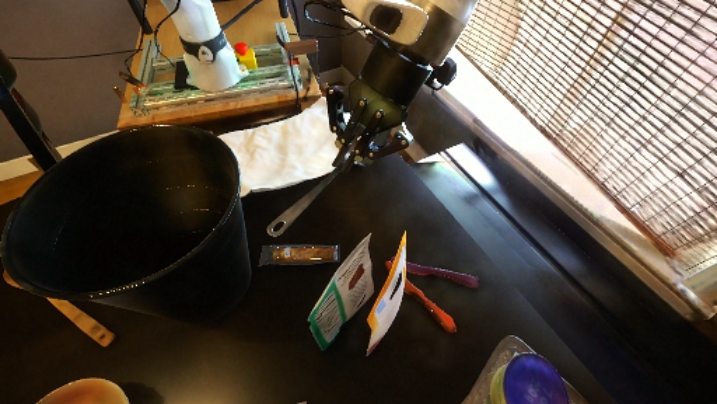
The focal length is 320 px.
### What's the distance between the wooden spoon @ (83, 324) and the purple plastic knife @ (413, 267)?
Roughly 61.0 centimeters in a straight line.

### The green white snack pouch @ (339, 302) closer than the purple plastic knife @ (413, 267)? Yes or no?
yes

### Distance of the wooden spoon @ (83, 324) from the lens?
About 56.9 centimeters from the camera.

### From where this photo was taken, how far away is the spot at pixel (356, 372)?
53.2 centimeters or so.

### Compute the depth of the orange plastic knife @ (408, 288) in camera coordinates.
Around 61.7 centimeters.

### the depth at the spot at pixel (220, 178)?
Maybe 53.4 centimeters.

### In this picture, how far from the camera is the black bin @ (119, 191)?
Close to 51.7 centimeters.

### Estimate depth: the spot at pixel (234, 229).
Maybe 44.3 centimeters.

